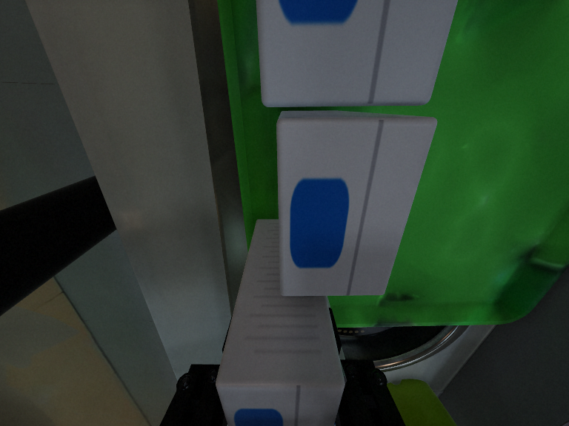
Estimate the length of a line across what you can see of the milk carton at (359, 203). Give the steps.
Physical span ≈ 3.9 cm
Edge pixels: (278, 203), (412, 203)
Span in the image = 412 - 278 = 134 px
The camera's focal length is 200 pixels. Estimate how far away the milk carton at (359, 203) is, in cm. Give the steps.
Depth = focal length · physical span / span in the image = 200 · 3.9 / 134 = 5.8 cm
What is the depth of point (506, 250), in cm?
19.8
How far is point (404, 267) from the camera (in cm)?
20.7
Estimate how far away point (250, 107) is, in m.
0.130
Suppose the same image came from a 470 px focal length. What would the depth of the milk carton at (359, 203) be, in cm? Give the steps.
Depth = focal length · physical span / span in the image = 470 · 3.9 / 134 = 13.7 cm
